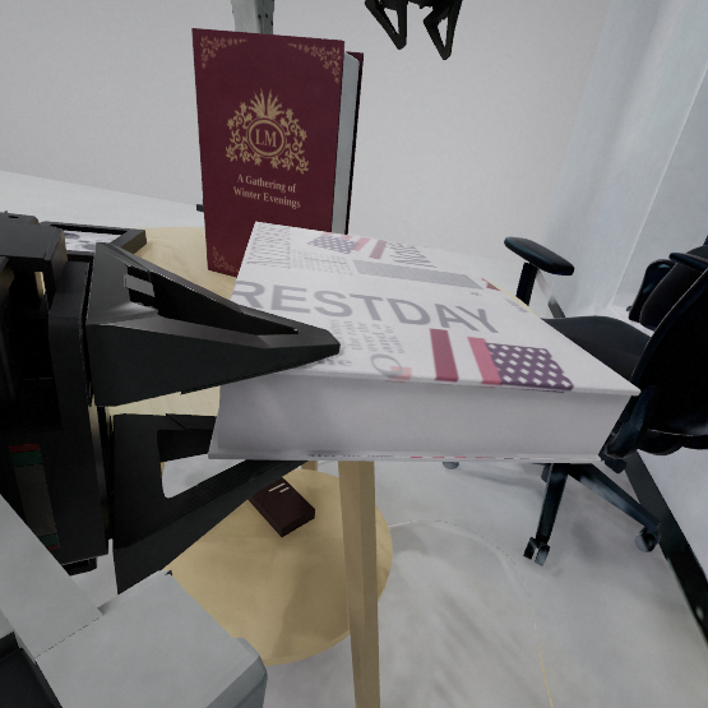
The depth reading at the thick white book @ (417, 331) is 0.187 meters.
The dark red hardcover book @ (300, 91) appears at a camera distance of 0.391 meters.
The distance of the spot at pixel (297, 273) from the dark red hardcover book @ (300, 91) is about 0.242 meters.
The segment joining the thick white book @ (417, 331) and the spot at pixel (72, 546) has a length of 0.140 meters.
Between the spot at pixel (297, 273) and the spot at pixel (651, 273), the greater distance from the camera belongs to the spot at pixel (651, 273).
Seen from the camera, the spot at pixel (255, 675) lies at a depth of 0.061 meters.
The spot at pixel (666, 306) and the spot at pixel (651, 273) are 0.210 meters apart.
